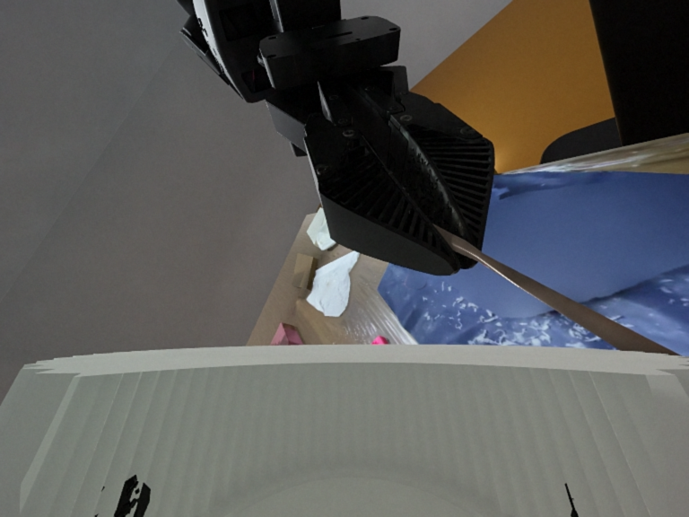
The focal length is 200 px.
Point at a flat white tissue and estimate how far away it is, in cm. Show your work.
Location: (334, 295)
Endpoints: (323, 314), (336, 259)
Span in the image = √((336 - 323)² + (314 - 259)²) = 57 px
Actual span ≈ 15.4 cm
Depth = focal length · actual span / span in the image = 200 · 15.4 / 57 = 54.0 cm
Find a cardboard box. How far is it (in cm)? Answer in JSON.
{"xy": [303, 278], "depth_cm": 68.3}
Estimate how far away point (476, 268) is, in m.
0.258
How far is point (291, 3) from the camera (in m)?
0.131
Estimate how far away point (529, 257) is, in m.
0.218
